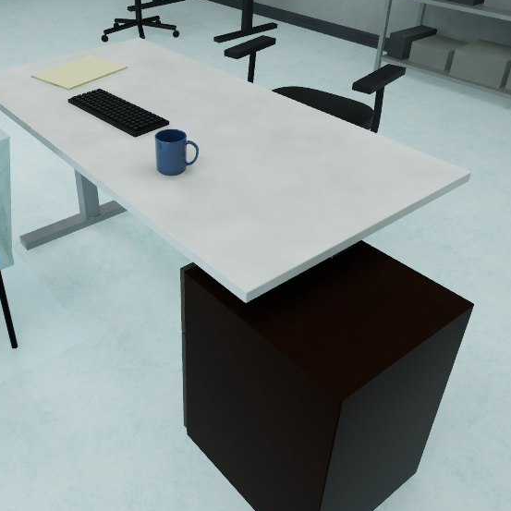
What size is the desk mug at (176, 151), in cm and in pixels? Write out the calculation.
True size ≈ 11.9 cm
Edge pixels: (175, 129), (178, 175)
Size in the image = √((178 − 175)² + (175 − 129)²) = 46 px
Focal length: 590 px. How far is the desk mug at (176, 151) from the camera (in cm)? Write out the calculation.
Distance from the camera = focal length × true size ÷ size in the image = 590 × 11.9 ÷ 46 = 152.6 cm
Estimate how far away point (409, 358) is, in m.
1.16
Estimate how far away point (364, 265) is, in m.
1.36
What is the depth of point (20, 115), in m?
1.83
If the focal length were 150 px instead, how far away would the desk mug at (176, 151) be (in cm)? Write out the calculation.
Distance from the camera = focal length × true size ÷ size in the image = 150 × 11.9 ÷ 46 = 38.8 cm
